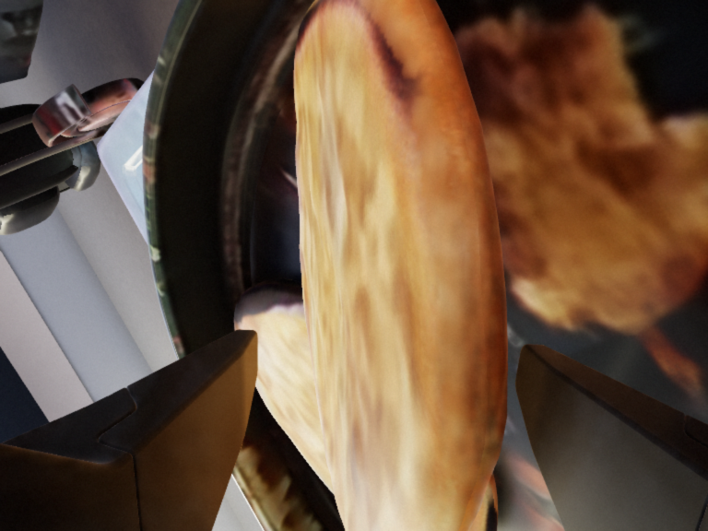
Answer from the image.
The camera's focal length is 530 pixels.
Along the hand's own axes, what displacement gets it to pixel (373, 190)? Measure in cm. Left: 0.3 centimeters, then up: 3.4 centimeters, then forward: 1.2 centimeters
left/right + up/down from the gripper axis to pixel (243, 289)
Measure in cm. Left: 8.0 centimeters, then down: 7.5 centimeters
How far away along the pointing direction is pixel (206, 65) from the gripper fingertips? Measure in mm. 126 millimeters
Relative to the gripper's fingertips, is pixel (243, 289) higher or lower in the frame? Higher
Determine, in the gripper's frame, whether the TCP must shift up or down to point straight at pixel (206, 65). Up
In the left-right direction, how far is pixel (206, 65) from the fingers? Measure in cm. Left: 6.5 centimeters
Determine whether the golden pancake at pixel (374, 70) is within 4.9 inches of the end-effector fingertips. Yep
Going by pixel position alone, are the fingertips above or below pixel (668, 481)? Above
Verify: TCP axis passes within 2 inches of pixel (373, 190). Yep
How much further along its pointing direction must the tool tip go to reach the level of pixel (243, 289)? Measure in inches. 9.0 inches
